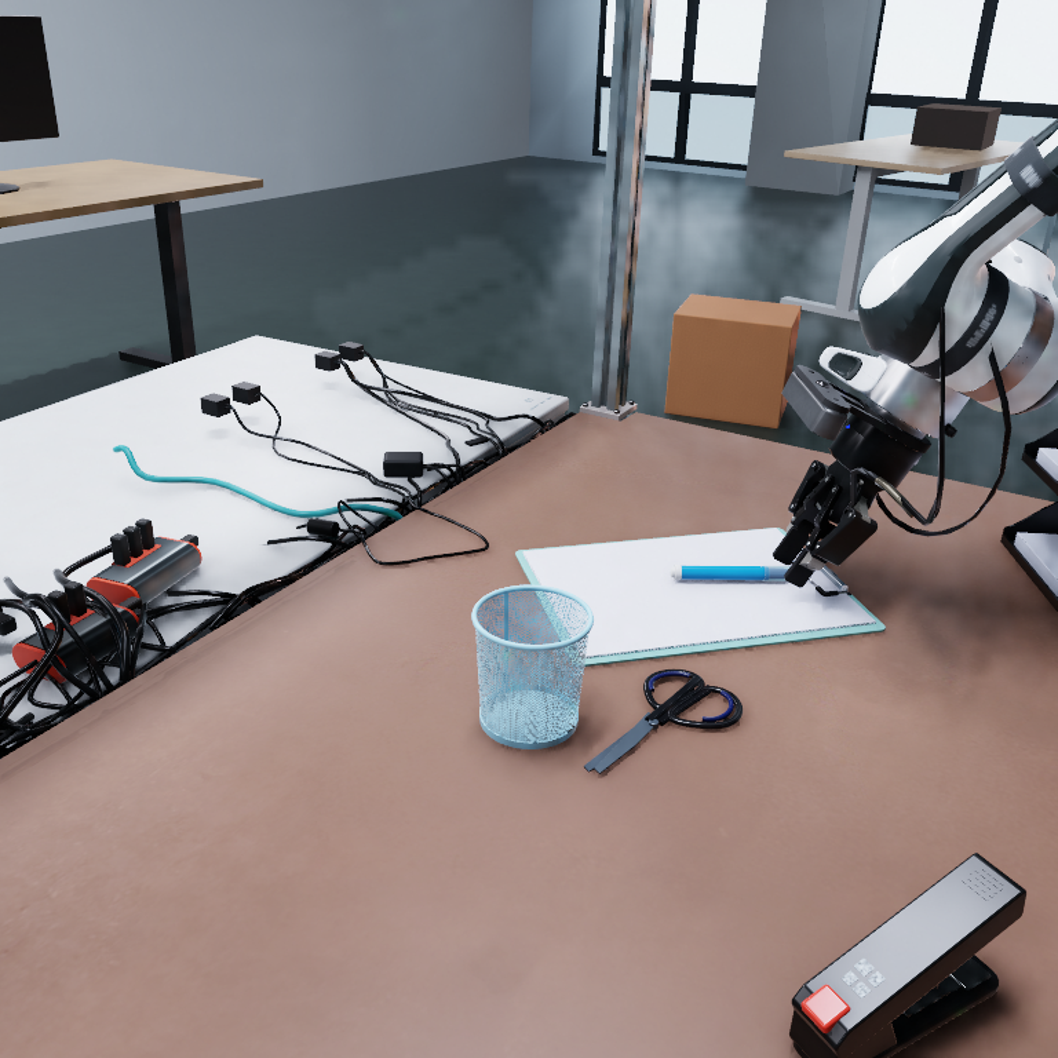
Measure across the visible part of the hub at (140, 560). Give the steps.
Real size ≈ 6.7 cm
Endpoints: (122, 534), (163, 592)
Size in pixels = √((163 - 122)² + (592 - 534)²) = 71 px
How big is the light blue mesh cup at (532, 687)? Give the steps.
Real size ≈ 13.0 cm
Endpoints: (532, 585), (532, 749)
Size in pixels = 749 - 585 = 164 px
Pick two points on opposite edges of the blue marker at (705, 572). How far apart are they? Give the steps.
Real size ≈ 9.7 cm
Endpoints: (669, 572), (764, 572)
Size in pixels = 764 - 669 = 95 px
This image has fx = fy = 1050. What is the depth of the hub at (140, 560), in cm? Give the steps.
Depth = focal length · real size / size in pixels = 1050 · 6.7 / 71 = 99.1 cm
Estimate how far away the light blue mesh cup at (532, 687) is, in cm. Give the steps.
Depth = focal length · real size / size in pixels = 1050 · 13.0 / 164 = 83.2 cm
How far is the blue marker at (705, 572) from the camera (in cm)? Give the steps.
Depth = focal length · real size / size in pixels = 1050 · 9.7 / 95 = 107.2 cm
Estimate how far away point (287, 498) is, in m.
1.256
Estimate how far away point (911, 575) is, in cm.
111.3
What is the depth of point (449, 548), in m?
1.133
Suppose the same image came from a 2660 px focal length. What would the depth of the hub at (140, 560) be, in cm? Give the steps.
Depth = focal length · real size / size in pixels = 2660 · 6.7 / 71 = 251.0 cm
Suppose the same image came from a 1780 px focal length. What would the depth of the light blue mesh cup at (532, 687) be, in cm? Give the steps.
Depth = focal length · real size / size in pixels = 1780 · 13.0 / 164 = 141.1 cm
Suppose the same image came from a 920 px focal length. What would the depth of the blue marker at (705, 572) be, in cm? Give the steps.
Depth = focal length · real size / size in pixels = 920 · 9.7 / 95 = 93.9 cm
